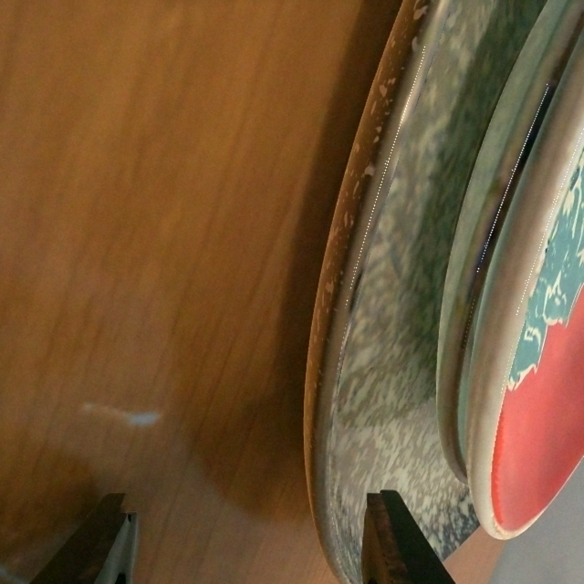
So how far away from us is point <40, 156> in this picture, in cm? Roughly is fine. 8
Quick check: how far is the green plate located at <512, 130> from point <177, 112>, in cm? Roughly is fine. 7
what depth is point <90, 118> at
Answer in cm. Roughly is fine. 9
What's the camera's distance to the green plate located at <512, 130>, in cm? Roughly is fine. 13
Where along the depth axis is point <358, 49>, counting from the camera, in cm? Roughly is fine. 13
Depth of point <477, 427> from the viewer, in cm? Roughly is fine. 14
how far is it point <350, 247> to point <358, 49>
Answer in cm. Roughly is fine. 4
